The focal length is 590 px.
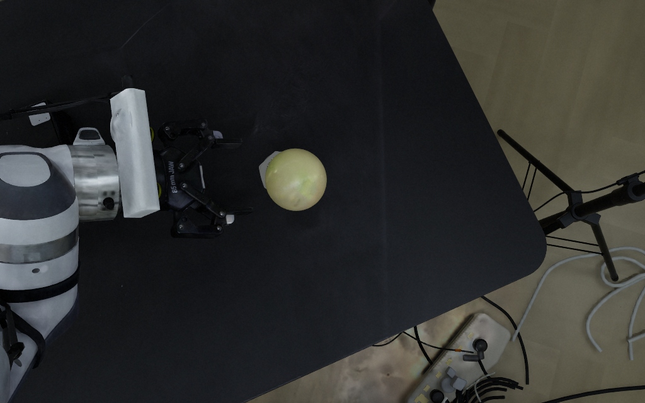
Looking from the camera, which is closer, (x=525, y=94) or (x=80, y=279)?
(x=80, y=279)

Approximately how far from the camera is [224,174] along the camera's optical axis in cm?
85.1

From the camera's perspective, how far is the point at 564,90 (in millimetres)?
1641

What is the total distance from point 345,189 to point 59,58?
470mm

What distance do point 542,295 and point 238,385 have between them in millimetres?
1016

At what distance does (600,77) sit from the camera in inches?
64.84

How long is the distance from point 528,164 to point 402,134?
86.7 centimetres

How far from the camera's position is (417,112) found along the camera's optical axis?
866mm

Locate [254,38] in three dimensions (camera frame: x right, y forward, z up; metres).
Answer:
(-0.103, 0.886, 0.246)

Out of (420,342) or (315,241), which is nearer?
(315,241)

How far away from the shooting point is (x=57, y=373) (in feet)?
2.639

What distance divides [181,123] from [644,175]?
136.1 cm

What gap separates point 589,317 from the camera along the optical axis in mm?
1519

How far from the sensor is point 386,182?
848mm

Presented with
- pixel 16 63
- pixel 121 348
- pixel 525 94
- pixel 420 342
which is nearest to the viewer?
pixel 121 348

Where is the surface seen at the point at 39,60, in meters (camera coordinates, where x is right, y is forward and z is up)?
(-0.423, 0.881, 0.210)

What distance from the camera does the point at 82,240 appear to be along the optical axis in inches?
32.87
